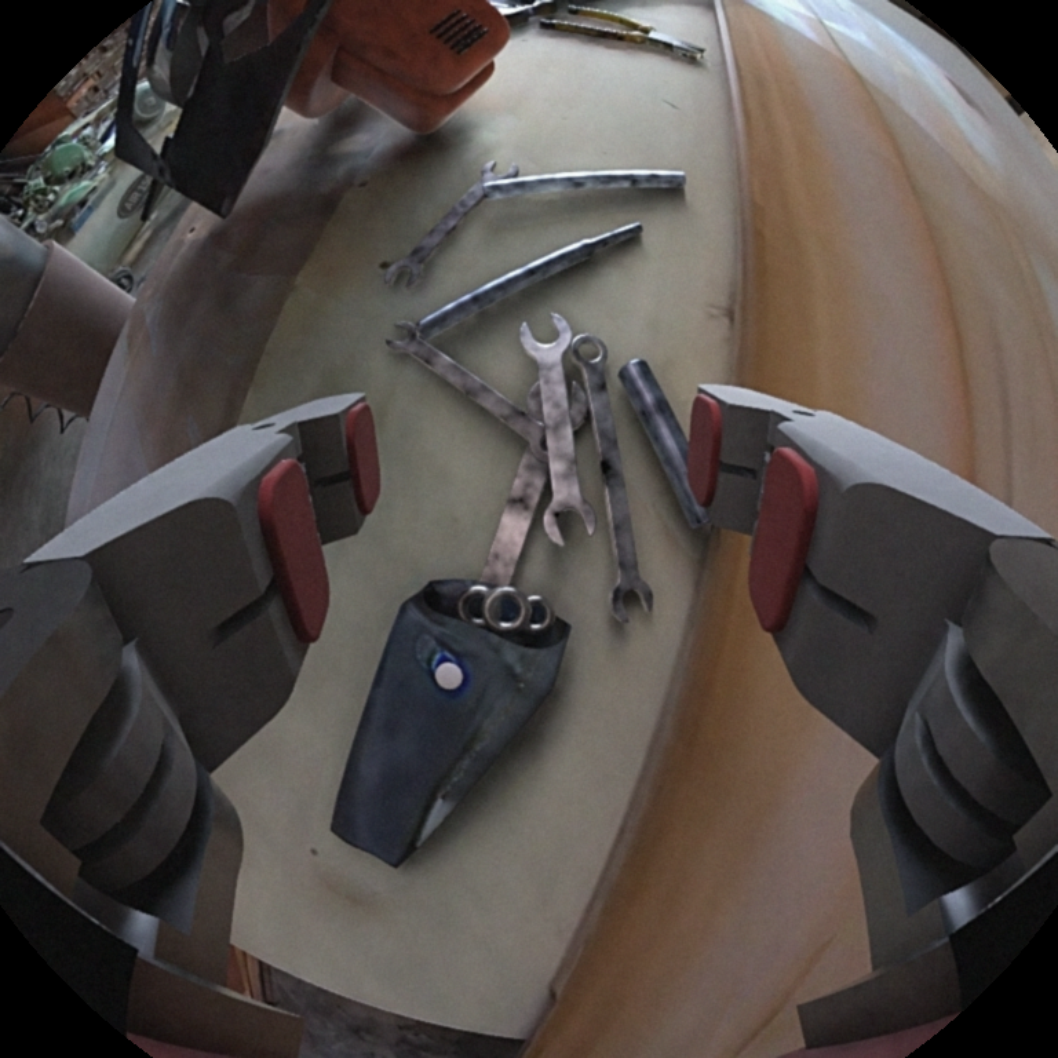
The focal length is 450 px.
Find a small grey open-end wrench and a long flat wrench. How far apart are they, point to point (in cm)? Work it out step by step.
Small grey open-end wrench: at (495, 402), depth ≈ 22.0 cm
Long flat wrench: at (528, 482), depth ≈ 22.0 cm
Offset in the image plane ≈ 4.4 cm
Depth offset = 22.0 - 22.0 = 0.0 cm
Straight-line distance = √(offset in the image plane² + depth offset²) = √(4.4² + 0.0²) = 4.4 cm
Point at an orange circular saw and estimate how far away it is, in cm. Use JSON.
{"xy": [411, 73], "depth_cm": 17.0}
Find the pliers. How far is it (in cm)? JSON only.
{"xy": [685, 51], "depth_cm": 25.3}
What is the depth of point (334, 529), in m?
0.113
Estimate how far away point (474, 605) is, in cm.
21.4
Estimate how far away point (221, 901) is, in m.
0.028
